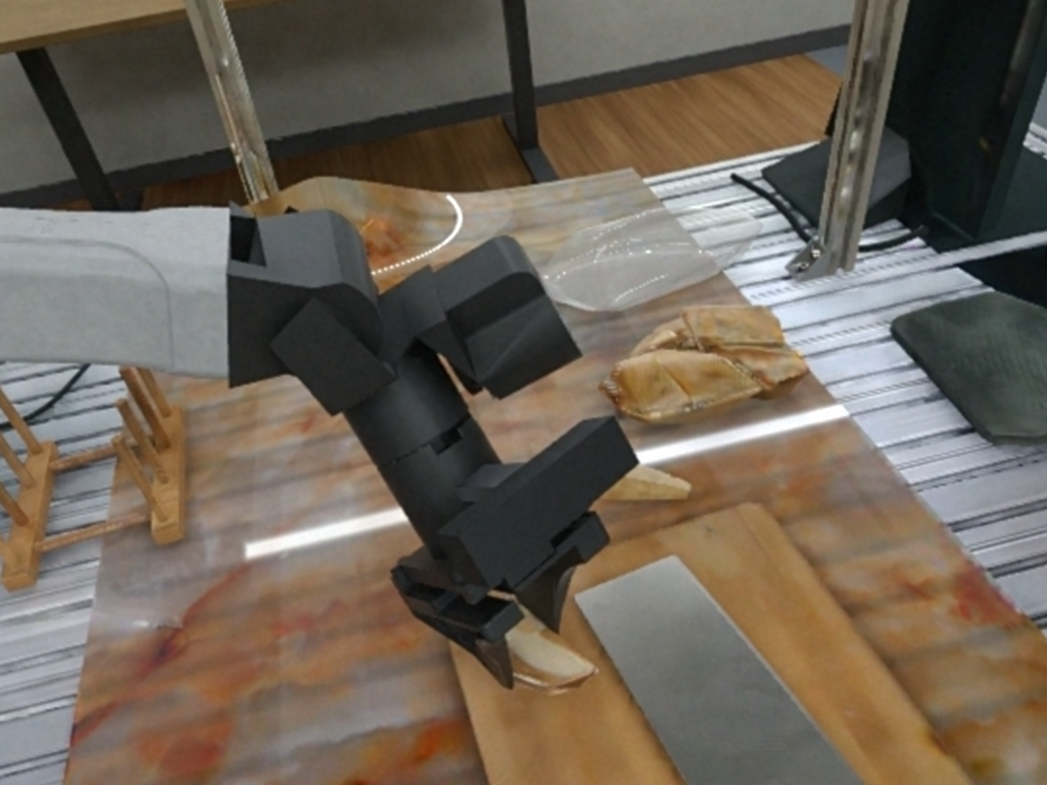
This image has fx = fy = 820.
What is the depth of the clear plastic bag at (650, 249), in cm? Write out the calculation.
Physical size: about 8.5 cm
Edge pixels: (640, 213), (664, 295)
Size in the image = sqrt((664 - 640)^2 + (295 - 213)^2) = 85 px
Depth = focal length * physical size / size in the image = 820 * 8.5 / 85 = 82.0 cm
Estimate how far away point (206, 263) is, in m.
0.323
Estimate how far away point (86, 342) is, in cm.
33.2
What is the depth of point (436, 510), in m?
0.398
